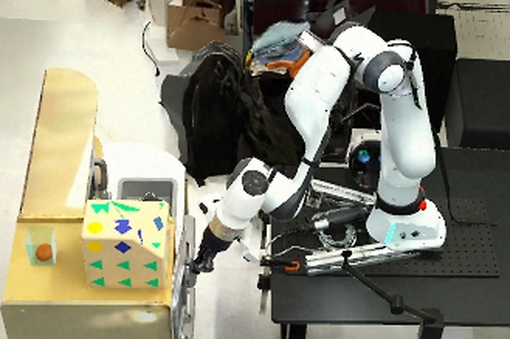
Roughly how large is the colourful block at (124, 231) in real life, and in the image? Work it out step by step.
True size: about 20.3 cm
Edges: (123, 287), (126, 199)
Size in the image = sqrt((126 - 123)^2 + (287 - 199)^2) = 88 px
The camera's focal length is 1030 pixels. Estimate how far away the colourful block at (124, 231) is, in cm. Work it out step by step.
Depth = focal length * true size / size in the image = 1030 * 20.3 / 88 = 237.6 cm
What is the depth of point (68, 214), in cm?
257.5
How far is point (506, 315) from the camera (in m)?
2.812
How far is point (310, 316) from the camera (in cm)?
276.8
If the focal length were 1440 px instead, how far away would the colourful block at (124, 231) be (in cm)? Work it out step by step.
Depth = focal length * true size / size in the image = 1440 * 20.3 / 88 = 332.2 cm
